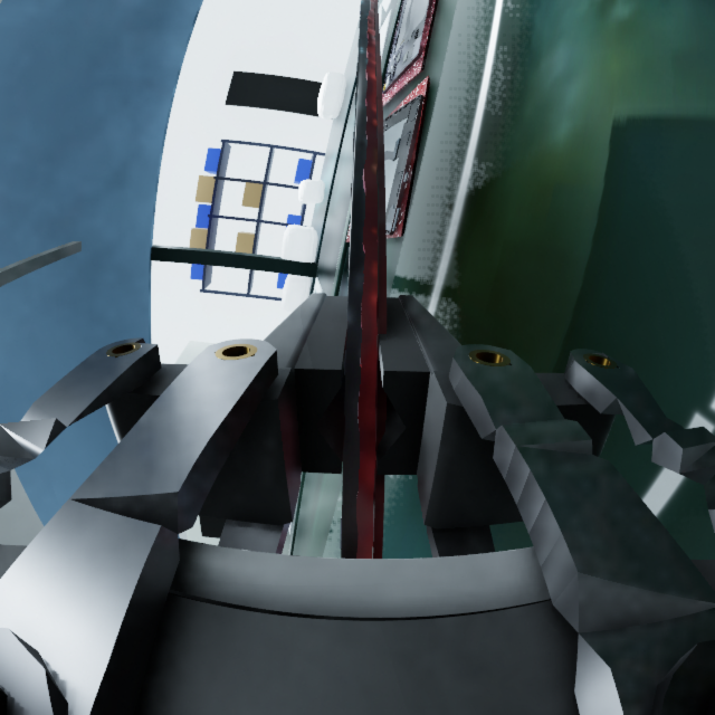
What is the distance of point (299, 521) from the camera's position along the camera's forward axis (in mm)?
877

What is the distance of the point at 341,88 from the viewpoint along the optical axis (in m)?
0.906

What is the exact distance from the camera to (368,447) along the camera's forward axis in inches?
2.45

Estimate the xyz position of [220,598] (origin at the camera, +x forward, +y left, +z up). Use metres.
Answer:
(0.019, 0.010, -0.017)

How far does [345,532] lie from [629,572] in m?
0.066

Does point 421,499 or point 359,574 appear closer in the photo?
point 359,574

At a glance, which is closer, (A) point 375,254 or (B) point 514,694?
(B) point 514,694

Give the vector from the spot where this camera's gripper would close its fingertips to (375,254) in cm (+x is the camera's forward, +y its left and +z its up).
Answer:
(-3.4, -0.3, 1.4)

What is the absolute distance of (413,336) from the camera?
7.1 cm

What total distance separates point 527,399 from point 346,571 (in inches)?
1.05

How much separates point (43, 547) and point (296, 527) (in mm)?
1048

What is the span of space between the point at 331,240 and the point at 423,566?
82.4 centimetres

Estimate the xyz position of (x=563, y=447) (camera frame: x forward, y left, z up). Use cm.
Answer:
(2.7, -1.9, -0.8)

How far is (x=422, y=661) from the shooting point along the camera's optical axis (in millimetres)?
15

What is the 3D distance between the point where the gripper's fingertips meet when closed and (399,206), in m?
0.289

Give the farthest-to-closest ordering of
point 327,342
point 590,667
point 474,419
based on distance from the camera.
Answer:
point 327,342 → point 474,419 → point 590,667

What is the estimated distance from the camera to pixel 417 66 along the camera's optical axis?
1.080ft

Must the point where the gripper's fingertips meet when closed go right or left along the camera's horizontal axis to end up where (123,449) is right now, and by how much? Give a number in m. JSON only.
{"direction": "left", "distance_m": 0.021}

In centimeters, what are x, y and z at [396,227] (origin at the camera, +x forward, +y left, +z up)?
(36.2, -4.2, 14.1)

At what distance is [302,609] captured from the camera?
0.019 meters

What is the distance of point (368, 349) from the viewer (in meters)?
0.066

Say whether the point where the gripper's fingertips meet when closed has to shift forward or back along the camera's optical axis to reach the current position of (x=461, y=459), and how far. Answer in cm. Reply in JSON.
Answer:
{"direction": "back", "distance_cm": 6.0}

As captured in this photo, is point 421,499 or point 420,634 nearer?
point 420,634

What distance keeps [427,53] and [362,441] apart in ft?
1.508

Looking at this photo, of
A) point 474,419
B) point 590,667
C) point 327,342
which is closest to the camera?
point 590,667

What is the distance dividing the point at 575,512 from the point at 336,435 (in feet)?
0.167

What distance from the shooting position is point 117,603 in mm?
12
